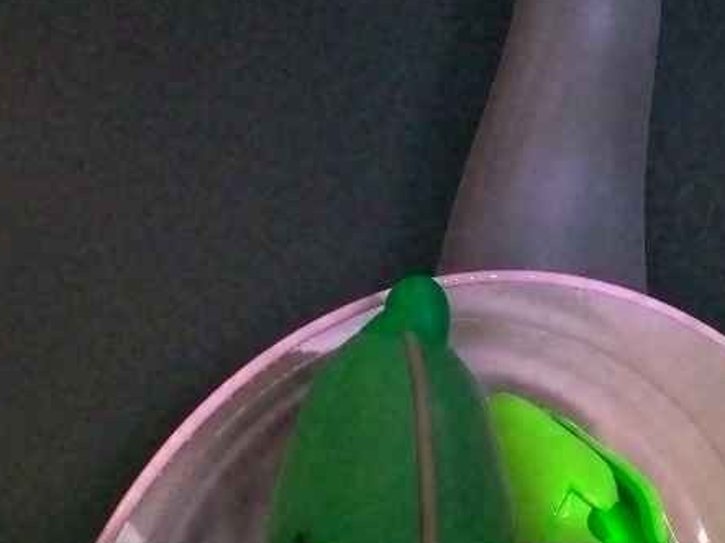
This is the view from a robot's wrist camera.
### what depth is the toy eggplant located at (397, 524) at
2.5 in

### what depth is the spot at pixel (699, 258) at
5.2 in

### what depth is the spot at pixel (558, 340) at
4.3 in

